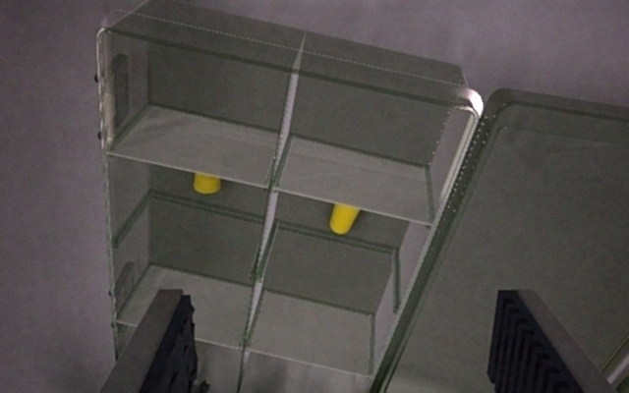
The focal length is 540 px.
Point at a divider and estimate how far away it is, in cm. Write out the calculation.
Pixel: (291, 334)
Edges: (257, 321), (368, 346)
Apparent size = sqrt((368 - 257)**2 + (346 - 321)**2) = 114 px
Real size ~ 5.7 cm
Distance from the camera = focal length * real size / apparent size = 540 * 5.7 / 114 = 27.0 cm
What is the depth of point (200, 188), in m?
0.245
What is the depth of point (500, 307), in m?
0.126
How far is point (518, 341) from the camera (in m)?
0.115
